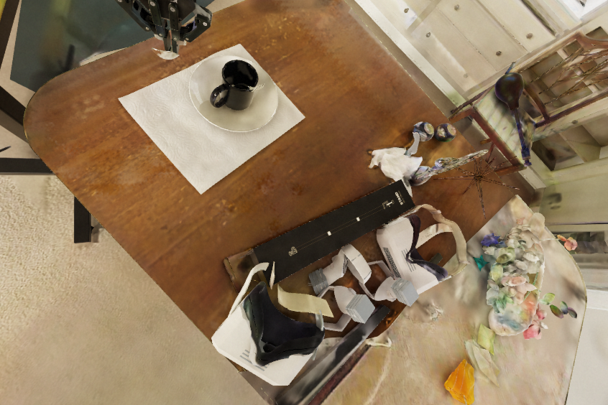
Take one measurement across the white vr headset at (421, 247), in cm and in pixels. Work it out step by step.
Actual size ≈ 22.3 cm
Endpoints: (388, 265), (459, 228)
Size in the image = √((459 - 388)² + (265 - 228)²) = 80 px
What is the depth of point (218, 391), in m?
1.130
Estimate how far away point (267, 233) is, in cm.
61.7
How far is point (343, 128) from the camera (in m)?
0.783
